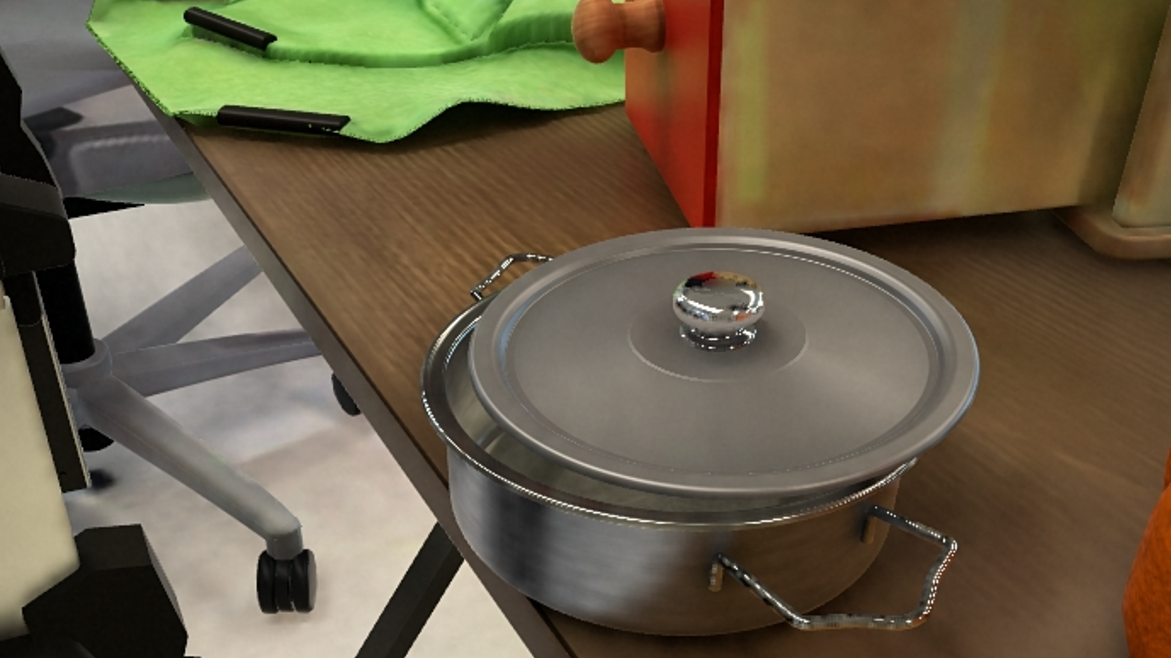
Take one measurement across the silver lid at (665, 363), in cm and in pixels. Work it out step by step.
Physical span ≈ 9.7 cm
Edges: (467, 363), (980, 363)
Apparent span = 980 − 467 = 513 px
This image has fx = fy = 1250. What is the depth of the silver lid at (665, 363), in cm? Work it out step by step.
Distance from the camera = focal length × physical span / apparent span = 1250 × 9.7 / 513 = 23.6 cm
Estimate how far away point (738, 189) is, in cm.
34.5
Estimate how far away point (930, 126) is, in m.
0.34
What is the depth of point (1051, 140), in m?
0.35
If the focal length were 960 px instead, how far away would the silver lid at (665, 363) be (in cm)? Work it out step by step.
Distance from the camera = focal length × physical span / apparent span = 960 × 9.7 / 513 = 18.2 cm
